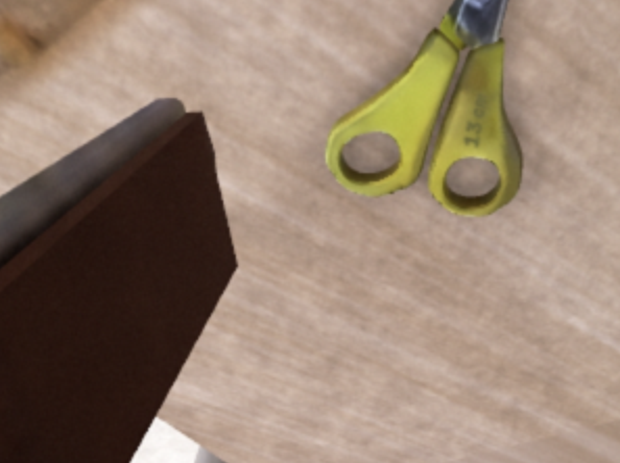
- how about point 76,441, is it farther than 2.3 centimeters from the camera
(A) No (B) Yes
- B
- Kindly provide the distance between point 138,361 and point 199,188.
(A) 2.5 centimeters (B) 1.1 centimeters (C) 0.2 centimeters (D) 0.5 centimeters
- A
- From where this photo was taken, how far away is the yellow handled scissors @ 481,19?
(A) 36.6 centimeters (B) 16.8 centimeters (C) 7.7 centimeters (D) 3.6 centimeters
- B
- What depth does the camera see point 502,46 at?
(A) 24.2 centimeters (B) 17.1 centimeters
- B
